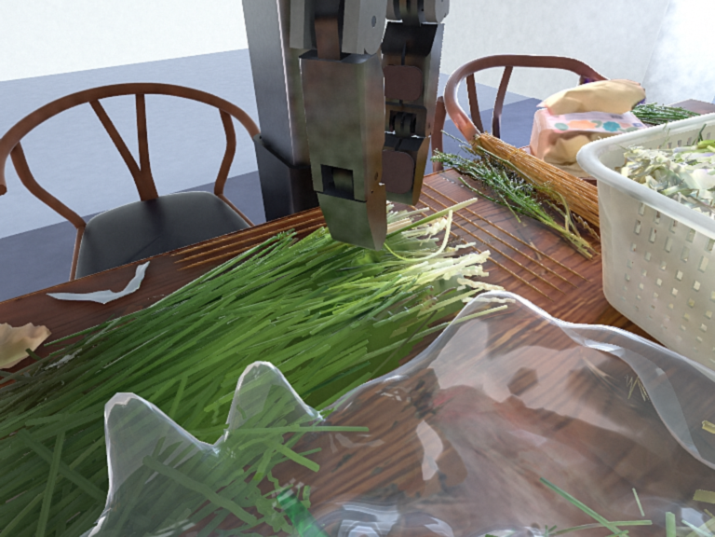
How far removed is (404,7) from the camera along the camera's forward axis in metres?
0.29

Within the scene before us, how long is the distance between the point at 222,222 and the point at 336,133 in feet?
3.01

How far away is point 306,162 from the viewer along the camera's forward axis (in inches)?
21.08

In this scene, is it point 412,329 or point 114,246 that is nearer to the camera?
point 412,329

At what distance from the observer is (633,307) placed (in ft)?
1.13

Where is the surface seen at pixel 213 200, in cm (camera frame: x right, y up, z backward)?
(-37.9, 17.8, -119.9)

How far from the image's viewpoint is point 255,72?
55.0 centimetres

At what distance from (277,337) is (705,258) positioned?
15.82 inches

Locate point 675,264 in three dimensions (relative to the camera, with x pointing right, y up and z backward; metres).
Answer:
(0.201, 0.003, -0.288)

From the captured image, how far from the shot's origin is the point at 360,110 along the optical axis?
22.7 cm

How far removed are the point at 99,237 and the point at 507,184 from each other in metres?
0.93

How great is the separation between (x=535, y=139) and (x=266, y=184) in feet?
1.21

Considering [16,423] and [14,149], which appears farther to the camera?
[14,149]

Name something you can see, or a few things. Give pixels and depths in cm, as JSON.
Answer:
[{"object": "chair", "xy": [155, 233], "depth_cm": 105.8}, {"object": "small white strip", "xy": [136, 282], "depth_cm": 40.9}, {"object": "green onion", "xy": [409, 227], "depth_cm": 37.5}]

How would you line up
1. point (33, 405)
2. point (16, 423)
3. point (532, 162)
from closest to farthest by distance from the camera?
point (16, 423), point (33, 405), point (532, 162)

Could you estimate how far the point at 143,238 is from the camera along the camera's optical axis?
1042 mm

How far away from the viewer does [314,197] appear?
1.818 feet

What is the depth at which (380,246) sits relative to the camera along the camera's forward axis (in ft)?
1.01
